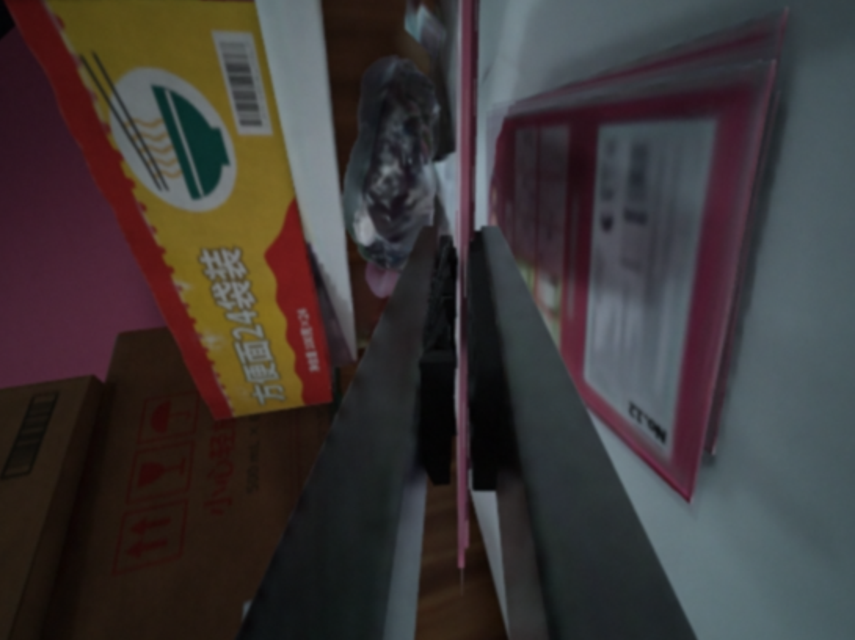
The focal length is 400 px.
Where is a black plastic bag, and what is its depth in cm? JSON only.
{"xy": [396, 118], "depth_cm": 36.0}
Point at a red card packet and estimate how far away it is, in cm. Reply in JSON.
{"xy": [596, 212], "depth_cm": 16.7}
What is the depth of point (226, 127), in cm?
31.0
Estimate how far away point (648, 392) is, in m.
0.150
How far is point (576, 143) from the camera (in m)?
0.175
